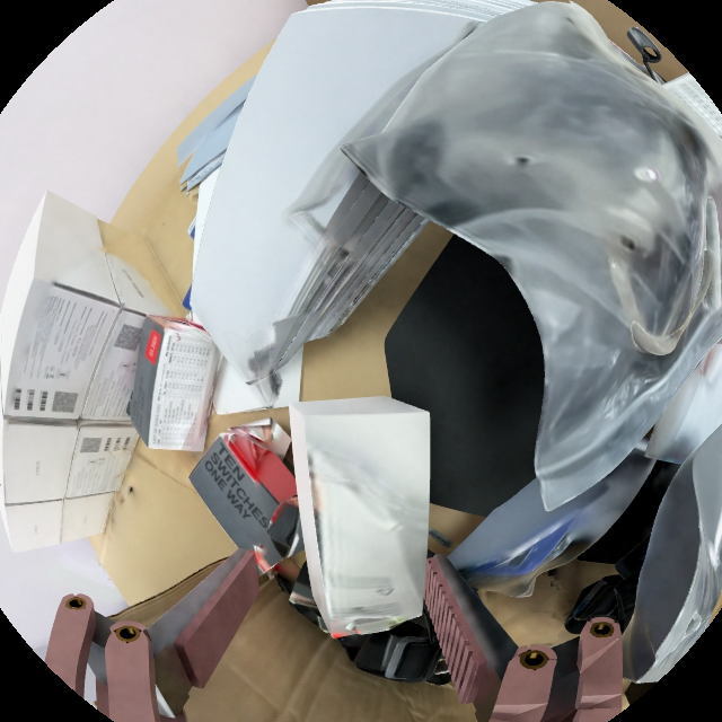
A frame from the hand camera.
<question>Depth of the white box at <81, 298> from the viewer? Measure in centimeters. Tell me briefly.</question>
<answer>The depth is 14.2 centimeters.</answer>
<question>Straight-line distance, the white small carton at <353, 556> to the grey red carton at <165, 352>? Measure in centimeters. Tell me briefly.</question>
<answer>My estimate is 18.9 centimeters.</answer>
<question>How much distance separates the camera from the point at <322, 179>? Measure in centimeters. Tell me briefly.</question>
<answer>10.1 centimeters or so.</answer>
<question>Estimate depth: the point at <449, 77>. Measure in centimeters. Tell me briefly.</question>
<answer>That's 5.5 centimeters.</answer>
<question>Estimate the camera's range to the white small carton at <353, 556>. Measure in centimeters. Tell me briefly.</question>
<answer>9.0 centimeters or so.</answer>
